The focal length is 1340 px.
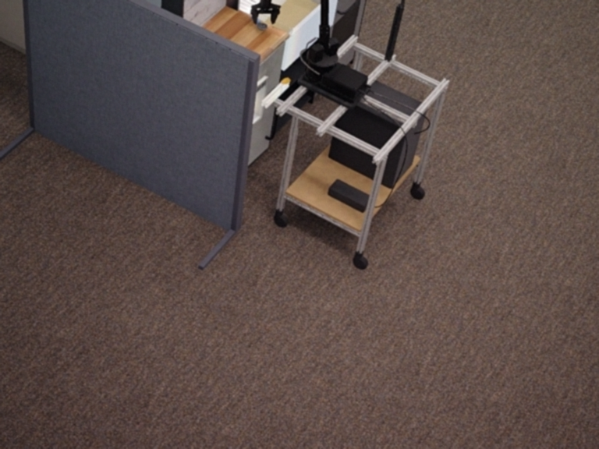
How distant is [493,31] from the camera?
17.902 ft

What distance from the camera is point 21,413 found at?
3.836 m

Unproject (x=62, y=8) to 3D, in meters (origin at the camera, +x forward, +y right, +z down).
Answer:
(4.164, -0.738, -0.672)

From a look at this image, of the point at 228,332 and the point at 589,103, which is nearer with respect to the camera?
the point at 228,332

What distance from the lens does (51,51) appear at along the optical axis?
4329 mm

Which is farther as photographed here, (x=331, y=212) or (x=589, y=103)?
(x=589, y=103)

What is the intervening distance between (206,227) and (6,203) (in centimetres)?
66.2

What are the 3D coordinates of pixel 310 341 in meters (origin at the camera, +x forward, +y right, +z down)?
(4.173, 0.035, 0.367)

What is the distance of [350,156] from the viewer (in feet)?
14.638

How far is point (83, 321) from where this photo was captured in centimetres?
410.3

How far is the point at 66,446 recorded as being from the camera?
378.0 centimetres

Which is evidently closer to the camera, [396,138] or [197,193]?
[396,138]

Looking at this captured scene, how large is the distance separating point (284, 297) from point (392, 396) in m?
0.493

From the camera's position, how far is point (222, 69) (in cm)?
396.8

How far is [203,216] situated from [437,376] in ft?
3.148

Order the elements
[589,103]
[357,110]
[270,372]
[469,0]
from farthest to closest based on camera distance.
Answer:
[469,0] > [589,103] > [357,110] > [270,372]

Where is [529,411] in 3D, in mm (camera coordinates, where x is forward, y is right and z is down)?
(4101, 705, 573)

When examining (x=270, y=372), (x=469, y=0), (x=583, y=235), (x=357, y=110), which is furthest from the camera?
(x=469, y=0)

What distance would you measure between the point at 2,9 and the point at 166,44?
1082mm

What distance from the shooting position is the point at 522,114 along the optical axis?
510.8 centimetres

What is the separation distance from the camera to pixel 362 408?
401.8cm

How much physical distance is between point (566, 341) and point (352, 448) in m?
0.864

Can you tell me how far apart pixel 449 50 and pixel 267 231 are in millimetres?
1314
